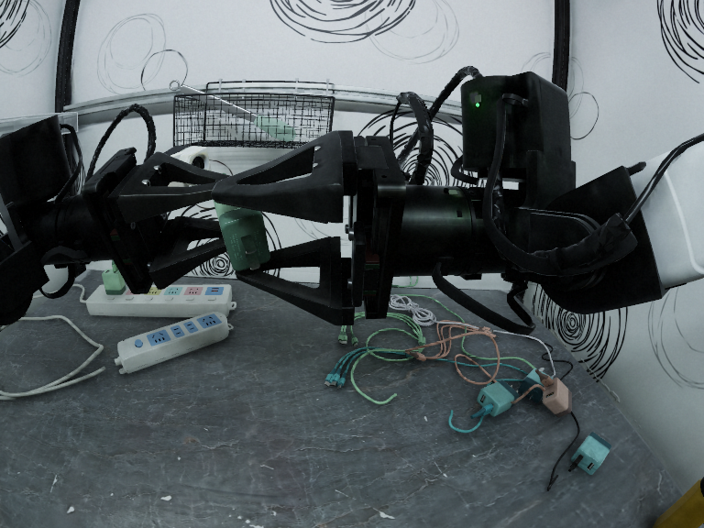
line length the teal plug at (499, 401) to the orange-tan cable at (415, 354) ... 143 mm.
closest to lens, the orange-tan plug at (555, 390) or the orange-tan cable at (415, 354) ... The orange-tan plug.
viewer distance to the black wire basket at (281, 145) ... 521 mm.
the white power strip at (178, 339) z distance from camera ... 434 mm.
